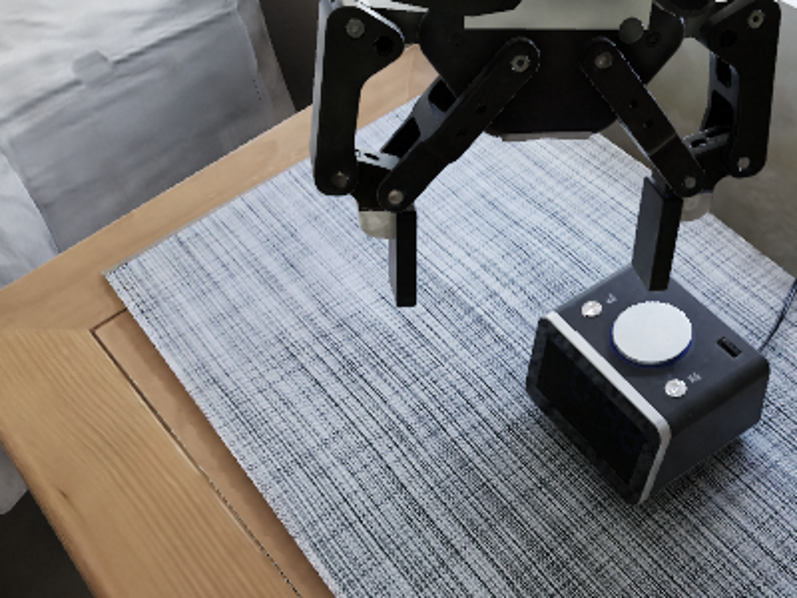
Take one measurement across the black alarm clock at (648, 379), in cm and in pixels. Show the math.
True span ~ 10.9 cm
Endpoints: (572, 297), (716, 452)
Apparent span = sqrt((716 - 572)**2 + (452 - 297)**2) = 212 px
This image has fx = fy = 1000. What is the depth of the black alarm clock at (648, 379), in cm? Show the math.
Depth = focal length * true span / apparent span = 1000 * 10.9 / 212 = 51.4 cm
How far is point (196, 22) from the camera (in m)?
0.910
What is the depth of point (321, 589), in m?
0.524
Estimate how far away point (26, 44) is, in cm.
83.9
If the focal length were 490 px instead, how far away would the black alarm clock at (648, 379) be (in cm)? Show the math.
Depth = focal length * true span / apparent span = 490 * 10.9 / 212 = 25.2 cm
